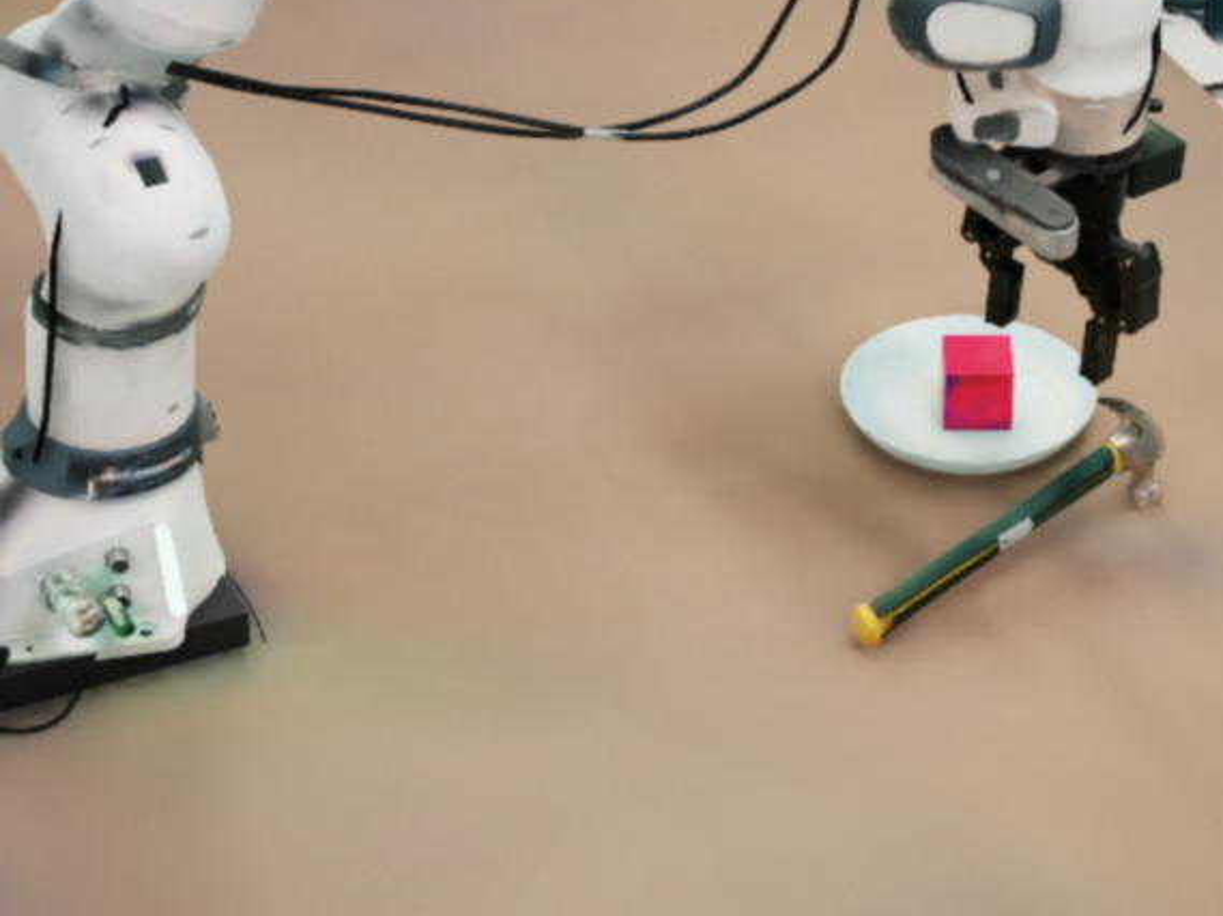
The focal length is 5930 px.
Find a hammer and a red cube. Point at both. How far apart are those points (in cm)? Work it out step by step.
Hammer: at (1133, 439), depth ≈ 409.8 cm
Red cube: at (972, 407), depth ≈ 420.1 cm
Gap across the image ≈ 11.1 cm
Depth gap = 420.1 − 409.8 = 10.3 cm
Straight-line distance = √(gap across the image² + depth gap²) = √(11.1² + 10.3²) = 15.1 cm
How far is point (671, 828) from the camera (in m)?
3.84
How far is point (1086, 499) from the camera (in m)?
4.15
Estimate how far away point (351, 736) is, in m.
3.92
